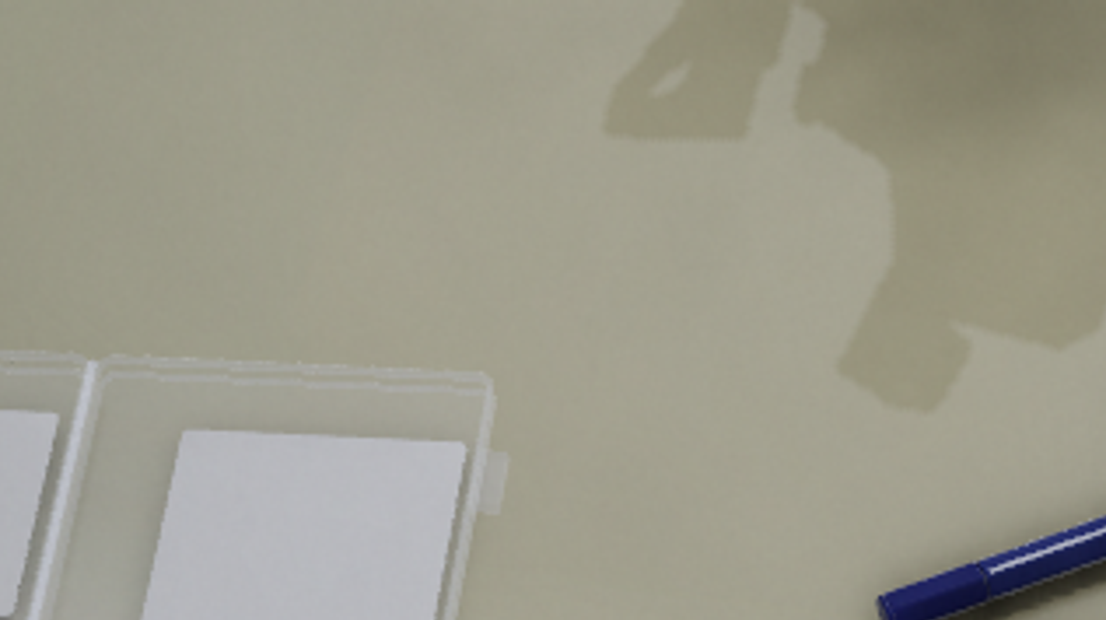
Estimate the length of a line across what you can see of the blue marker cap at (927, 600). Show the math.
True span ≈ 2.7 cm
Edges: (878, 618), (983, 581)
Span in the image = √((983 − 878)² + (618 − 581)²) = 111 px
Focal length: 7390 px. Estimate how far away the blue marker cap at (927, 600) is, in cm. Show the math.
Distance from the camera = focal length × true span / span in the image = 7390 × 2.7 / 111 = 179.8 cm
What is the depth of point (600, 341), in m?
1.897
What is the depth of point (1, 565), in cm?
185.8
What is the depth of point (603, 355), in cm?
189.4
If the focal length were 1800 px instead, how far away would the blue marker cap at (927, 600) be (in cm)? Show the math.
Distance from the camera = focal length × true span / span in the image = 1800 × 2.7 / 111 = 43.8 cm
